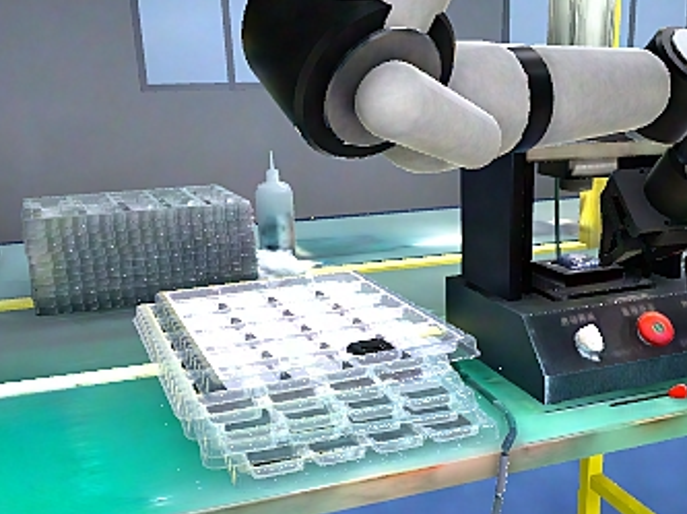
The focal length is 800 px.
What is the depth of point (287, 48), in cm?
35.4
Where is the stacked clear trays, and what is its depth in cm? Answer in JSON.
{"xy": [454, 413], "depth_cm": 72.4}
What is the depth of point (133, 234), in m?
1.174
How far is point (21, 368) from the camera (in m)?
0.976
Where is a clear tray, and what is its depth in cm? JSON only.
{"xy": [320, 312], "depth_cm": 85.6}
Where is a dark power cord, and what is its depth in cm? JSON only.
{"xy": [514, 430], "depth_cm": 72.8}
